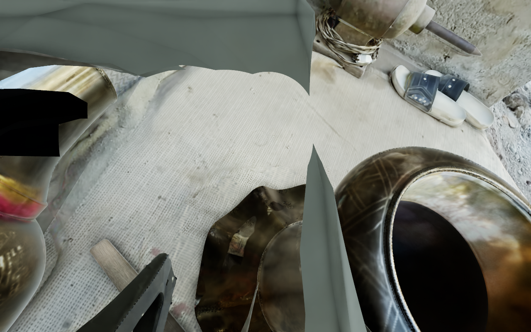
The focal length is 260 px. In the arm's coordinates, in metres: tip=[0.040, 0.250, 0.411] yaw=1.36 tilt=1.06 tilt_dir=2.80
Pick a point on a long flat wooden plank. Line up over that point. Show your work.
Long flat wooden plank: at (117, 274)
Where the gripper would land: (210, 284)
Error right in the image ≈ -0.138 m
Error up in the image ≈ 0.013 m
Image right, in the arm's axes = (cos(yaw), sin(yaw)) = (cos(1.36), sin(1.36)) = (0.209, 0.978)
Image up, in the arm's axes = (-sin(yaw), cos(yaw)) = (-0.978, 0.209)
Move = error right * image right + error up * image up = -0.138 * (0.209, 0.978) + 0.013 * (-0.978, 0.209) = (-0.042, -0.132) m
Goal = tip + move = (0.040, 0.250) + (-0.042, -0.132) = (-0.002, 0.118) m
Length of the move = sqrt((-0.042)^2 + (-0.132)^2) = 0.139 m
Lined up already (within 0.02 m)? 0.139 >= 0.02, so no
